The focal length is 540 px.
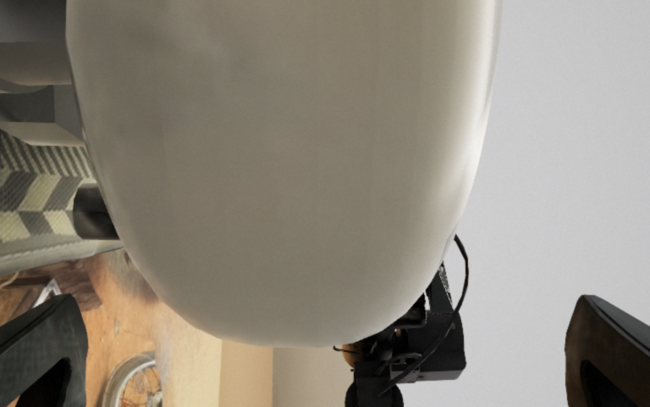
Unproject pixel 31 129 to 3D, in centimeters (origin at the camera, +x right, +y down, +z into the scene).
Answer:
(-8.8, -2.2, 16.3)

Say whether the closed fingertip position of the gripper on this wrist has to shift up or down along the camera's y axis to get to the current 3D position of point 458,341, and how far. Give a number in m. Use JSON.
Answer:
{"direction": "down", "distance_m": 0.119}

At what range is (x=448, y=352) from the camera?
1.849ft

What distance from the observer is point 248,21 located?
76 mm

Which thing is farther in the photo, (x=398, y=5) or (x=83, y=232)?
(x=83, y=232)

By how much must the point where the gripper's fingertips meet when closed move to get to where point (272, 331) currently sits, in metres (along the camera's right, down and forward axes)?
(-0.010, 0.003, 0.006)

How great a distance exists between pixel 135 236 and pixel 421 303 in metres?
0.439

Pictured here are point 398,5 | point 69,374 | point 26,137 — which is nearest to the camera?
point 398,5

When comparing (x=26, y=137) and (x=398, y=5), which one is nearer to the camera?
(x=398, y=5)

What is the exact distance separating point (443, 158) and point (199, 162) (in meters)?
0.040

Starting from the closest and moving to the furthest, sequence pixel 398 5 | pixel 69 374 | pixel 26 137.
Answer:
pixel 398 5 < pixel 69 374 < pixel 26 137

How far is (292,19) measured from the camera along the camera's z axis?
7.6 cm

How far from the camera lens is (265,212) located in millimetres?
87

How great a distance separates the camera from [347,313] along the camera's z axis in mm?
107

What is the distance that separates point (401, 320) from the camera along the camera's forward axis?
509mm

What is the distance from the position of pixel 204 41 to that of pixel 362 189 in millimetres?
32

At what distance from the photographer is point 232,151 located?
82mm

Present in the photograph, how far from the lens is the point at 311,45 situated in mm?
77

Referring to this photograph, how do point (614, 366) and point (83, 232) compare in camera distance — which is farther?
point (83, 232)

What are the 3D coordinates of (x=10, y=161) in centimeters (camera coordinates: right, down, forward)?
(-11.0, -1.5, 19.0)

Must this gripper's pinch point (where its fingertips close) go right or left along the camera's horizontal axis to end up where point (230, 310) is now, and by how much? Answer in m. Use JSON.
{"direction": "left", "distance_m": 0.018}

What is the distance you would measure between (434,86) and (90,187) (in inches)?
5.16

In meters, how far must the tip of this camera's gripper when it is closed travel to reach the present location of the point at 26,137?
0.124

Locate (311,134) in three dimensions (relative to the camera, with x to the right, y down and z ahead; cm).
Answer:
(-0.2, -1.0, 8.1)

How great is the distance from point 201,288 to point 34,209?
0.141m

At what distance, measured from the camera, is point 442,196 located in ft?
0.317
